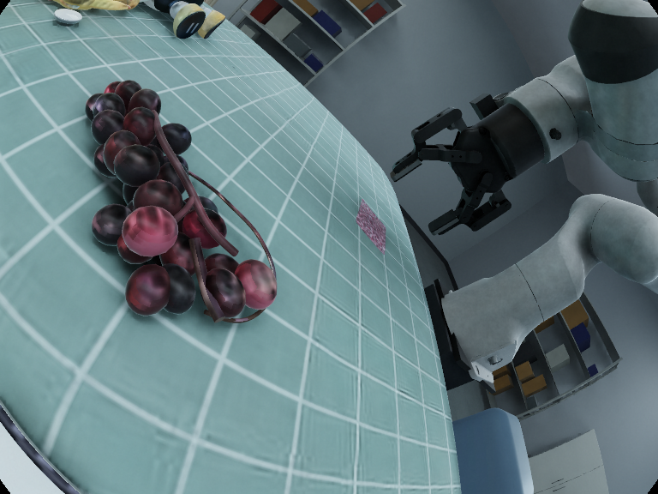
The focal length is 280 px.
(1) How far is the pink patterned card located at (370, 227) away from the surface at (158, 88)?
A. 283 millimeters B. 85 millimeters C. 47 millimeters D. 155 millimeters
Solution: A. 283 millimeters
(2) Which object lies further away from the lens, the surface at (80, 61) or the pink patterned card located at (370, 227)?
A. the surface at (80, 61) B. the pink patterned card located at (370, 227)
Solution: B. the pink patterned card located at (370, 227)
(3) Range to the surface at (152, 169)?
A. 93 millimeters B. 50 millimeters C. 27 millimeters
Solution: A. 93 millimeters
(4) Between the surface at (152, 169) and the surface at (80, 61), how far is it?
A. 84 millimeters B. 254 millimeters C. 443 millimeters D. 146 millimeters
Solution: D. 146 millimeters
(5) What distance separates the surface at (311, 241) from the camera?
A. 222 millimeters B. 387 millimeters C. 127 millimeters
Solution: A. 222 millimeters
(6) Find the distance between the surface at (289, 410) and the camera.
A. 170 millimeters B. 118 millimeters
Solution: B. 118 millimeters
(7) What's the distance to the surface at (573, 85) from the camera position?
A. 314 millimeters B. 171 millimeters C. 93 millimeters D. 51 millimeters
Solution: B. 171 millimeters
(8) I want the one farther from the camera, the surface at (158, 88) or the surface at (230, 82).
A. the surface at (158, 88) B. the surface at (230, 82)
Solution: B. the surface at (230, 82)
